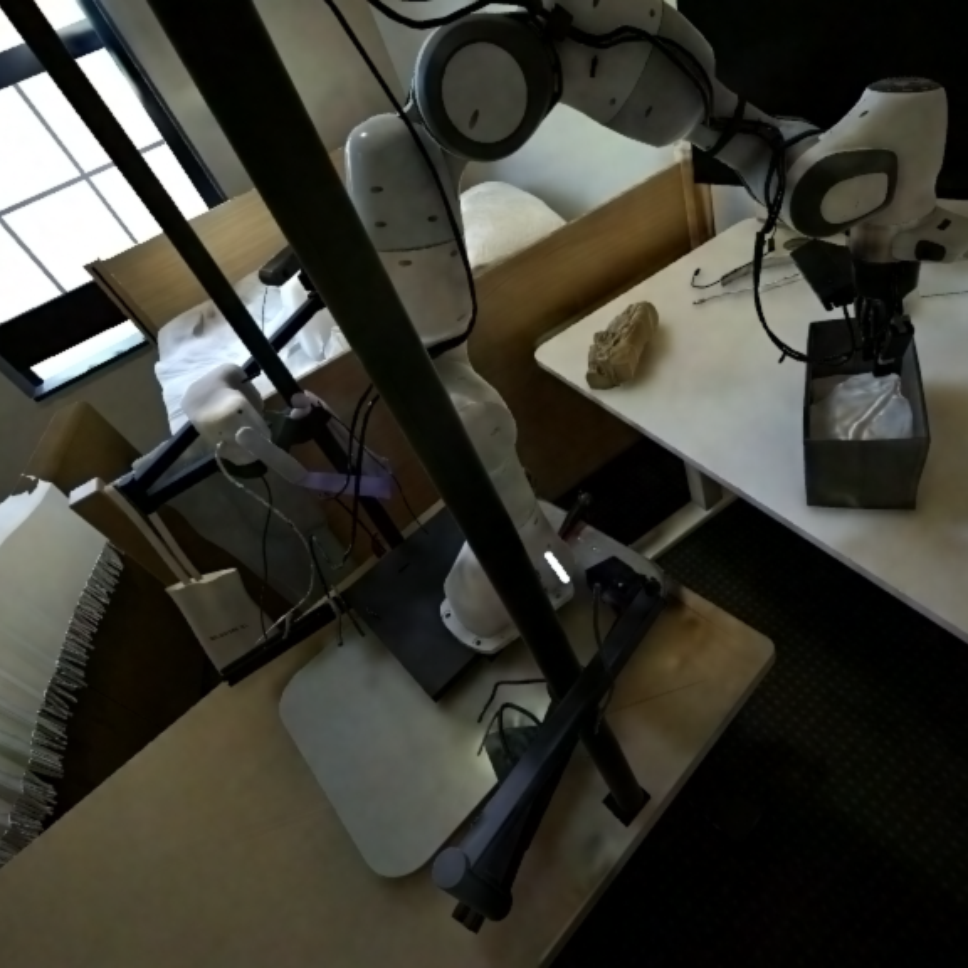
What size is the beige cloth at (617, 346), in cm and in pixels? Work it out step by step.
True span ≈ 20.9 cm
Opposite edges: (598, 389), (638, 301)
Apparent span = sqrt((638 - 598)^2 + (389 - 301)^2) = 97 px
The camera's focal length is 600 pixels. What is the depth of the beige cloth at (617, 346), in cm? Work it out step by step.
Distance from the camera = focal length * true span / apparent span = 600 * 20.9 / 97 = 129.3 cm
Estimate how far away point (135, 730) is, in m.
1.584
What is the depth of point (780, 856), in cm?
125.8
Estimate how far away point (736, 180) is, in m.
1.266
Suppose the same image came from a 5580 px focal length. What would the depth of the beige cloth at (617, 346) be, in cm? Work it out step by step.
Distance from the camera = focal length * true span / apparent span = 5580 * 20.9 / 97 = 1202.3 cm
